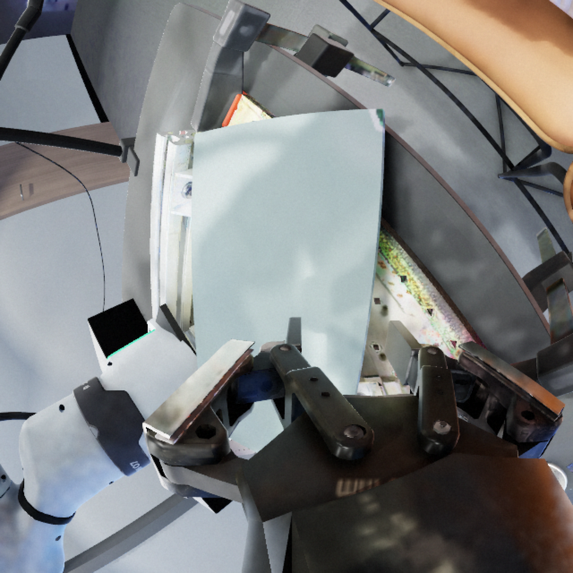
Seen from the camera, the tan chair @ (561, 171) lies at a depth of 149 millimeters.
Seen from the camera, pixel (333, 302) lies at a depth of 177 millimeters.
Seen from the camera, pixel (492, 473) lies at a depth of 31 millimeters.
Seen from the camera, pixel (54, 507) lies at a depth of 164 millimeters.
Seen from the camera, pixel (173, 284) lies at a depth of 312 millimeters.
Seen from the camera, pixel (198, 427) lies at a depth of 73 millimeters.
